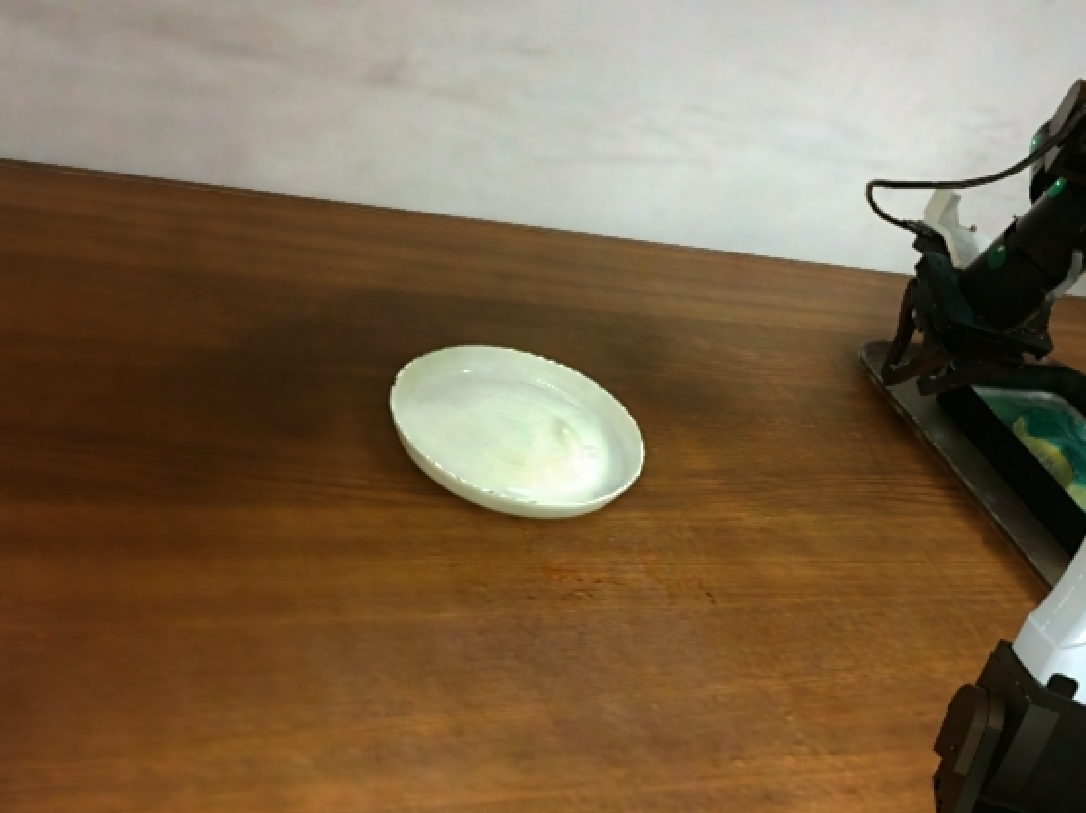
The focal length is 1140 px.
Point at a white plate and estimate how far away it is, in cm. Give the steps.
Pixel: (574, 441)
Opposite edges: (392, 391), (637, 473)
Apparent size = √((637 − 392)² + (473 − 391)²) = 258 px
True size ≈ 18.3 cm
Distance = focal length × true size / apparent size = 1140 × 18.3 / 258 = 80.9 cm
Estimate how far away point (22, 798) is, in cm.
50.3
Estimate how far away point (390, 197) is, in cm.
105.5
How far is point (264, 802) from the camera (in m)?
0.538
